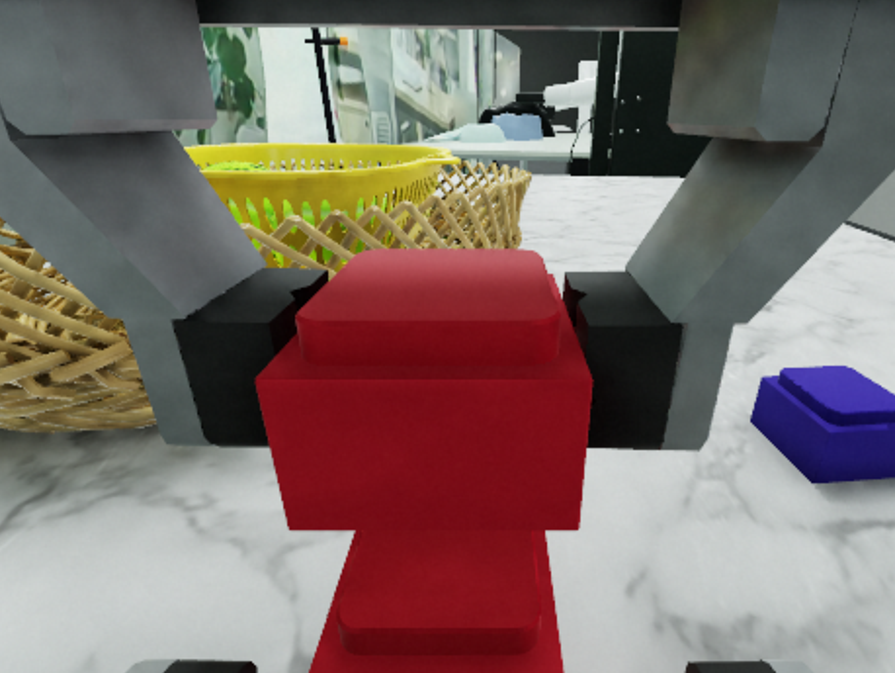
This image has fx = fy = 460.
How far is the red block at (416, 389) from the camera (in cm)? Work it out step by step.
True span: about 3.1 cm
Endpoints: (255, 389), (591, 389)
Span in pixels = 591 - 255 = 336 px
Depth = focal length * true span / span in pixels = 460 * 3.1 / 336 = 4.2 cm
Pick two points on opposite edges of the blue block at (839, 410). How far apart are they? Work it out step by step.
True span: about 3.9 cm
Endpoints: (839, 365), (839, 481)
Span in pixels = 481 - 365 = 116 px
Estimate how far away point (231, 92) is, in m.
0.829
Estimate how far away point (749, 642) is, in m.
0.099
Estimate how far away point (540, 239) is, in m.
0.417
